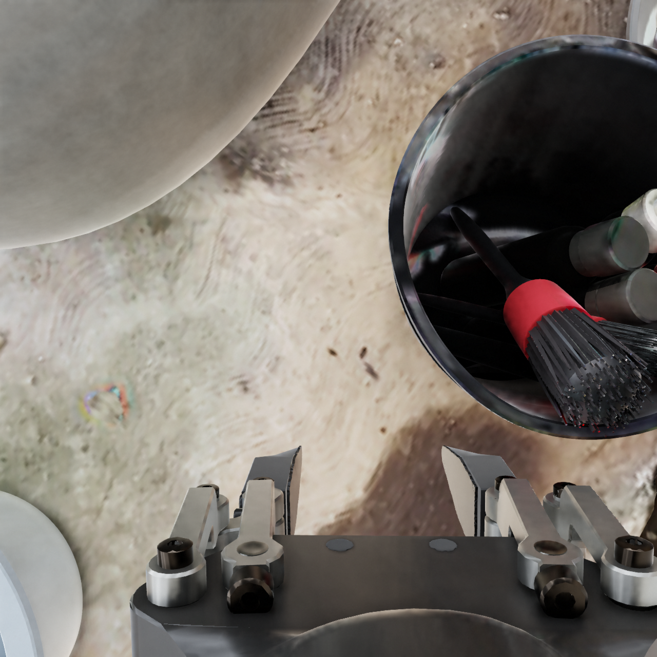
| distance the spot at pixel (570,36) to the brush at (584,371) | 13.9 centimetres |
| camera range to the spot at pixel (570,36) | 28.9 centimetres |
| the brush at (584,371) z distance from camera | 26.6 centimetres |
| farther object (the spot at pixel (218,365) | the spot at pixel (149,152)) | the spot at pixel (218,365) |
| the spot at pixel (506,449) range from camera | 46.2 centimetres |
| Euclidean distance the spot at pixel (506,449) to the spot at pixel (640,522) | 9.7 centimetres |
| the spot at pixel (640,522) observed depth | 45.5 centimetres |
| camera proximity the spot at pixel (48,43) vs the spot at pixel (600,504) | the spot at pixel (600,504) |
